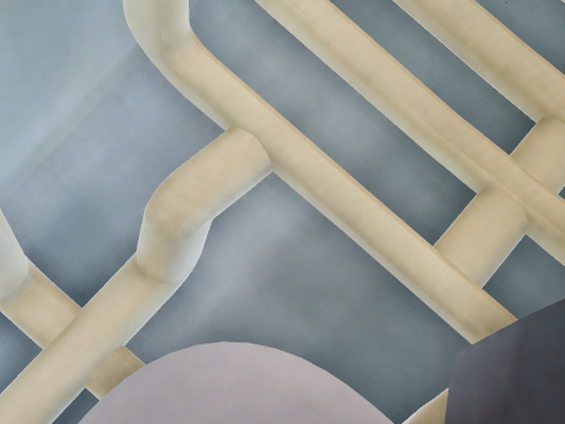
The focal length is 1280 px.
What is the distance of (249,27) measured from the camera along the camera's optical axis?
0.12 m

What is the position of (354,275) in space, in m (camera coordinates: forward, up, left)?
(0.117, -0.006, -0.007)

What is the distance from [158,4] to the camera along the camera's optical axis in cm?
8.7

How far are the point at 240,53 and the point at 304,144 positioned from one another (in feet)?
0.10

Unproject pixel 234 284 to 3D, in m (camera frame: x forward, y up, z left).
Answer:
(0.115, -0.007, 0.004)

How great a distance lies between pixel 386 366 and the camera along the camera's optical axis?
115mm

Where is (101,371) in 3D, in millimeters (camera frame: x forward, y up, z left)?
(104, -13, 15)

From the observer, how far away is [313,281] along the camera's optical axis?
11.6cm

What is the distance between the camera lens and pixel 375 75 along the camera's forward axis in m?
0.10

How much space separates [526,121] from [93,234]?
0.137 feet

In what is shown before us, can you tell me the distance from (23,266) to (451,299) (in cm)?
3.4

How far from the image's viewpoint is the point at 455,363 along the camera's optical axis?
0.263ft

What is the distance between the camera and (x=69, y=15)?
0.10 metres

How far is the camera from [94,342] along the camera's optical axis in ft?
0.34

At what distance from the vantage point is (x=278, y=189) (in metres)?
0.12
